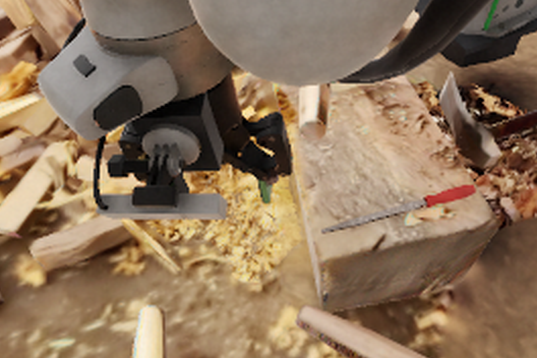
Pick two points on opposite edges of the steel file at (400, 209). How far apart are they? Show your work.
Actual size: about 19.7 cm
Edges: (321, 232), (475, 188)
Size in the image = sqrt((475 - 321)^2 + (232 - 188)^2) = 160 px
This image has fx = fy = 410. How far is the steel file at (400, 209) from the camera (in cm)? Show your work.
Distance = focal length * actual size / size in the image = 410 * 19.7 / 160 = 50.5 cm
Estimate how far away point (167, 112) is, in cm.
27.5
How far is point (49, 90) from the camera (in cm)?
25.5
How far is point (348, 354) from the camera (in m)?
0.543
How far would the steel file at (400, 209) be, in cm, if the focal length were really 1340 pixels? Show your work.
Distance = focal length * actual size / size in the image = 1340 * 19.7 / 160 = 165.0 cm
